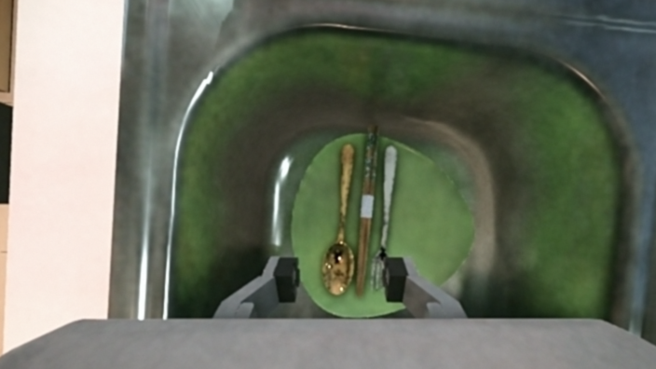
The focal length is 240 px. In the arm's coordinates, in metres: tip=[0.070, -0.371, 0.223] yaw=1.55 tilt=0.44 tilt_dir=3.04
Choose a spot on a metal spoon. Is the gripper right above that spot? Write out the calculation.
Metal spoon: at (335, 266)
Spot straight below the gripper: (336, 229)
Gap right in the image ≈ -0.001 m
Gap up in the image ≈ -0.049 m
Image right, in the arm's axes = (cos(yaw), sin(yaw)) = (cos(1.55), sin(1.55)) = (0.021, 1.000)
Image up, in the arm's axes = (-sin(yaw), cos(yaw)) = (-1.000, 0.021)
Move = gap right * image right + gap up * image up = -0.001 * (0.021, 1.000) + (-0.049) * (-1.000, 0.021) = (0.049, -0.002) m
Goal = tip + move = (0.070, -0.371) + (0.049, -0.002) = (0.119, -0.373) m
Length of the move = sqrt(0.049^2 + (-0.002)^2) = 0.049 m
Lined up (within 0.02 m)? 0.049 >= 0.02, so no
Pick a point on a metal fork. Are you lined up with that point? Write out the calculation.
Metal fork: at (390, 162)
Spot straight below the gripper: (336, 229)
Gap right in the image ≈ 0.069 m
Gap up in the image ≈ 0.088 m
Image right, in the arm's axes = (cos(yaw), sin(yaw)) = (cos(1.55), sin(1.55)) = (0.021, 1.000)
Image up, in the arm's axes = (-sin(yaw), cos(yaw)) = (-1.000, 0.021)
Move = gap right * image right + gap up * image up = 0.069 * (0.021, 1.000) + 0.088 * (-1.000, 0.021) = (-0.087, 0.071) m
Goal = tip + move = (0.070, -0.371) + (-0.087, 0.071) = (-0.017, -0.300) m
Length of the move = sqrt((-0.087)^2 + 0.071^2) = 0.112 m
Lined up (within 0.02 m)? 0.112 >= 0.02, so no
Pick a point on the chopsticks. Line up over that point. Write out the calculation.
Chopsticks: at (369, 181)
Spot straight below the gripper: (336, 229)
Gap right in the image ≈ 0.042 m
Gap up in the image ≈ 0.064 m
Image right, in the arm's axes = (cos(yaw), sin(yaw)) = (cos(1.55), sin(1.55)) = (0.021, 1.000)
Image up, in the arm's axes = (-sin(yaw), cos(yaw)) = (-1.000, 0.021)
Move = gap right * image right + gap up * image up = 0.042 * (0.021, 1.000) + 0.064 * (-1.000, 0.021) = (-0.063, 0.043) m
Goal = tip + move = (0.070, -0.371) + (-0.063, 0.043) = (0.007, -0.328) m
Length of the move = sqrt((-0.063)^2 + 0.043^2) = 0.076 m
Lined up to begin with (within 0.02 m)? 0.076 >= 0.02, so no
